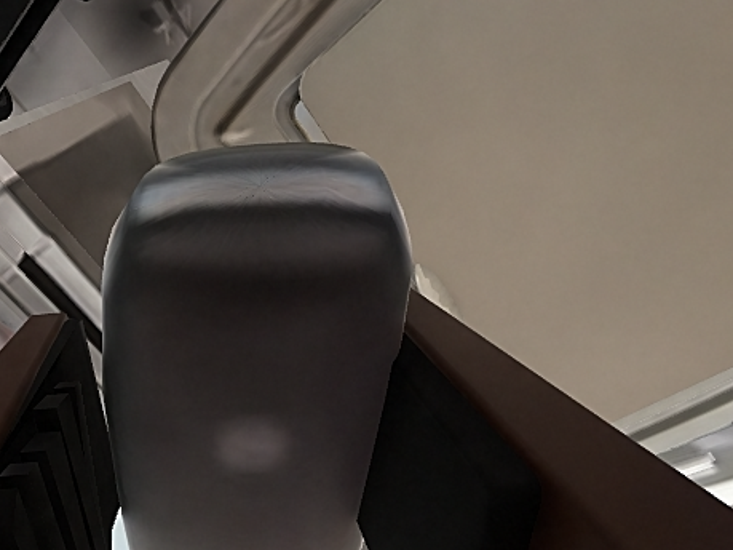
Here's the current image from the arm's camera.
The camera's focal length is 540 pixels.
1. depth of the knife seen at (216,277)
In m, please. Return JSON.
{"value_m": 0.038}
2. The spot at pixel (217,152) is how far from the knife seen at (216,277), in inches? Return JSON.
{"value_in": 0.5}
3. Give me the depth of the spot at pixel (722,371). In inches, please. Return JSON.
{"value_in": 19.2}
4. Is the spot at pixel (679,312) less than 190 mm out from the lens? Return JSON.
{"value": false}
